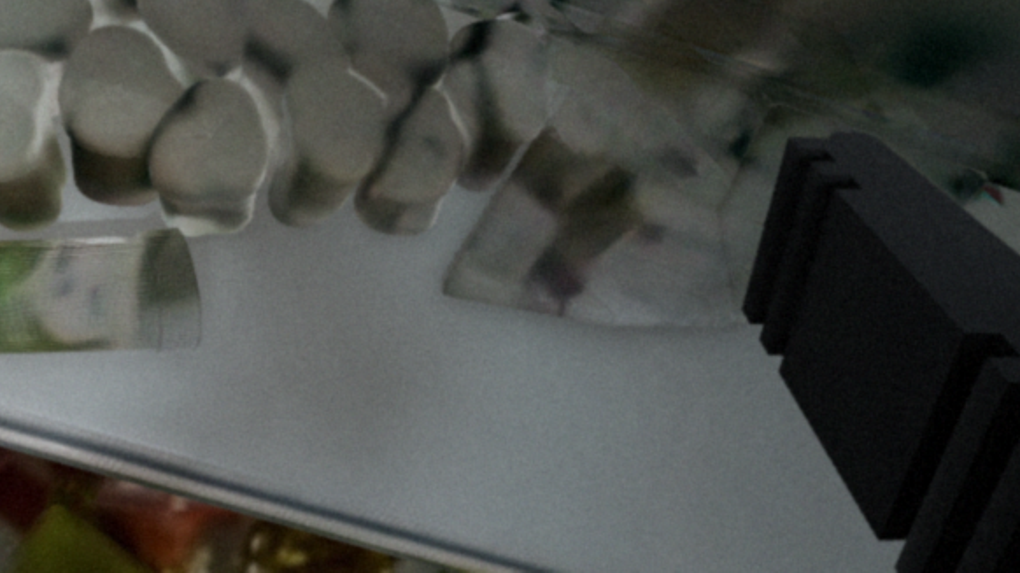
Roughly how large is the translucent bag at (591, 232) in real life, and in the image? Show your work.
Real size ≈ 12.5 cm
Endpoints: (487, 213), (723, 256)
Apparent size = √((723 - 487)² + (256 - 213)²) = 240 px
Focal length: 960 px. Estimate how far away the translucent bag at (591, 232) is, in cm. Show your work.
Depth = focal length × real size / apparent size = 960 × 12.5 / 240 = 50.0 cm
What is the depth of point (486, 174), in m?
0.476
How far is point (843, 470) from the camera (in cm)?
6.4
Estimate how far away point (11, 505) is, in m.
0.814
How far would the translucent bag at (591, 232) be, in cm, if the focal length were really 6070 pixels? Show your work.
Depth = focal length × real size / apparent size = 6070 × 12.5 / 240 = 316.1 cm
